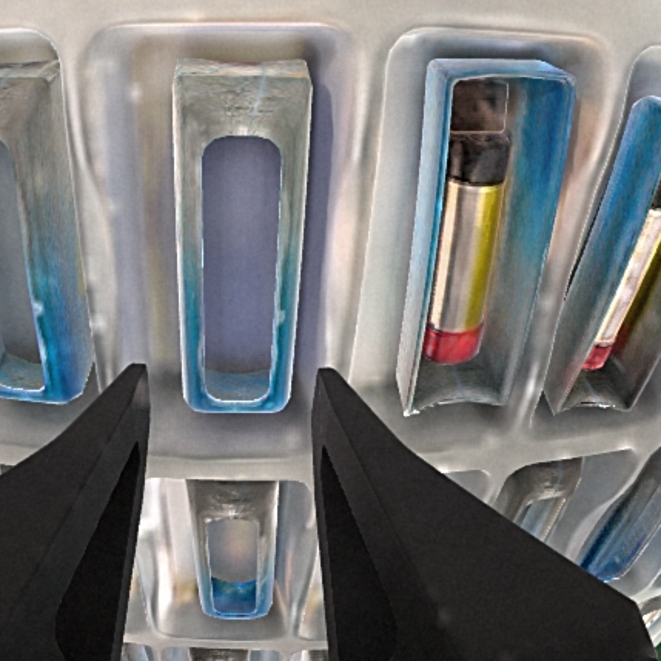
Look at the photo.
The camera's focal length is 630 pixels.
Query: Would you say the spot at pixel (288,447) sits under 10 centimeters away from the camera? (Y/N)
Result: N.
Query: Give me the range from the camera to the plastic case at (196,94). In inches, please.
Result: 3.9
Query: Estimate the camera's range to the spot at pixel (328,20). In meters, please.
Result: 0.091
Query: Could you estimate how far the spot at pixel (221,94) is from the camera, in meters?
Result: 0.099
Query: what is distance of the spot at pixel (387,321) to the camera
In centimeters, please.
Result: 15.8
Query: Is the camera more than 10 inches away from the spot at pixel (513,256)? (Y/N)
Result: N.
